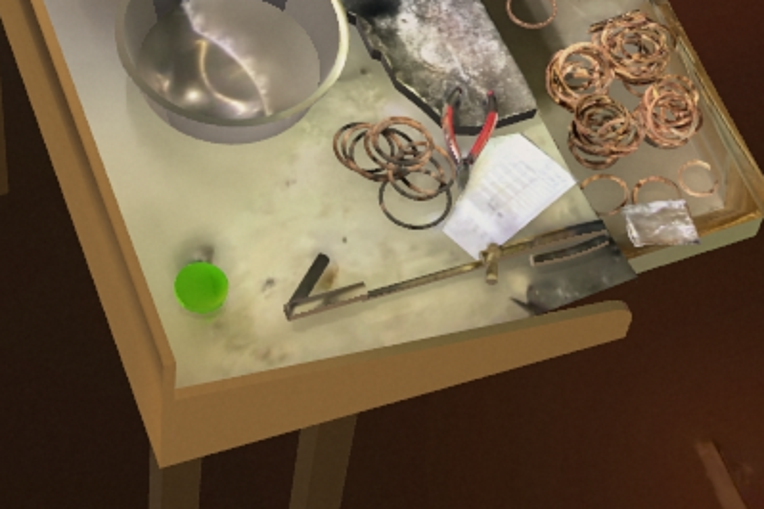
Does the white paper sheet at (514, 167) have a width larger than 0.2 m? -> nope
